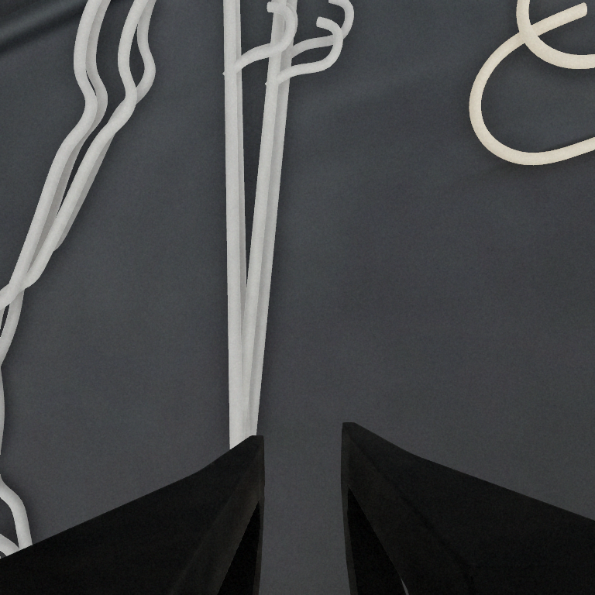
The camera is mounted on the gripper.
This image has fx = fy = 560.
Q1. Which horizontal and vertical shift centers the end effector on the cream hanger at (x=483, y=74)?
A1. Right by 0.071 m and up by 0.086 m.

Q2. What's the approach distance from the fingertips to the cream hanger at (x=483, y=74)?
A2. Roughly 0.129 m.

Q3. What is the remaining forward travel for the fingers to reach the white hanger at (x=246, y=363)?
A3. Roughly 0.093 m.

Q4. how far to the spot at pixel (x=290, y=28) from the fingertips
A4. Roughly 0.177 m.

Q5. How far must the arm move sideways so the gripper is aligned with the white hanger at (x=246, y=363)?
A5. Left by 0.020 m.

Q6. Am I supposed to move up or down in my camera frame to point at the spot at pixel (x=546, y=18)?
A6. Up.

Q7. What distance separates the spot at pixel (x=518, y=39) from the camera?
A7. Roughly 0.215 m.

